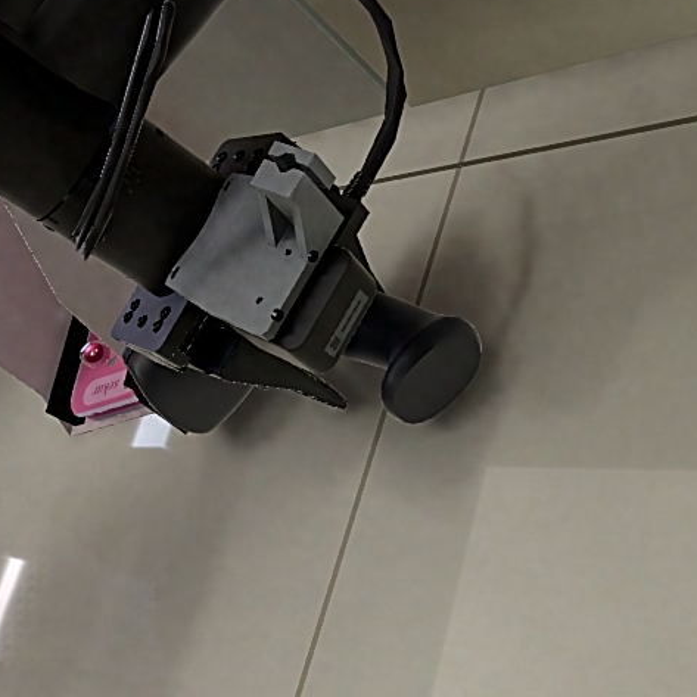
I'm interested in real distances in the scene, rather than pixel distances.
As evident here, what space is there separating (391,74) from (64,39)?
11.7cm

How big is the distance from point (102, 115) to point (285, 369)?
123 millimetres

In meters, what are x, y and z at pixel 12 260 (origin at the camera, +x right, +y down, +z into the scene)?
(-0.204, -0.053, 0.628)

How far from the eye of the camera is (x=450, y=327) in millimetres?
409

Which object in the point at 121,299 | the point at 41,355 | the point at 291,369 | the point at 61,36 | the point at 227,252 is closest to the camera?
the point at 61,36

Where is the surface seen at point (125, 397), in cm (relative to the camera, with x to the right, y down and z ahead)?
(-12.8, 2.8, 58.4)

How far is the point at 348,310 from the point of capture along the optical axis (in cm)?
36.0

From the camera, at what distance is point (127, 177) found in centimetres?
38.4

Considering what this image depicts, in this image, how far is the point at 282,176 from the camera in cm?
34.1

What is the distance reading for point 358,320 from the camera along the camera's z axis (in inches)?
14.45

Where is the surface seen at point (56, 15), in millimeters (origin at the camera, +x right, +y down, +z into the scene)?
(-94, -108, 340)

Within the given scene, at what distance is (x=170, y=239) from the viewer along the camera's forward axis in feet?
1.300

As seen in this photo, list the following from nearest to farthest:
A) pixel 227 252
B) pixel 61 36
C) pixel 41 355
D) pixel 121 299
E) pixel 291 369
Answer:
1. pixel 61 36
2. pixel 227 252
3. pixel 291 369
4. pixel 121 299
5. pixel 41 355

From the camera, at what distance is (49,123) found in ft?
1.209

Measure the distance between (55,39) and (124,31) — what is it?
0.076 feet

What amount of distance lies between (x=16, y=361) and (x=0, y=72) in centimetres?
28.9

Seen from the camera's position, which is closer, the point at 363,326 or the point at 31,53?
the point at 31,53

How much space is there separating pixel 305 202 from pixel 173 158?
8.1 centimetres

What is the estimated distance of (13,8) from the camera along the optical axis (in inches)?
13.42

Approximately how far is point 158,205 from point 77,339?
0.910 feet

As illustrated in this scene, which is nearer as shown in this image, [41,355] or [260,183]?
[260,183]

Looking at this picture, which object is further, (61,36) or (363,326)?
(363,326)

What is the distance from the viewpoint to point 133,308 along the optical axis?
438mm
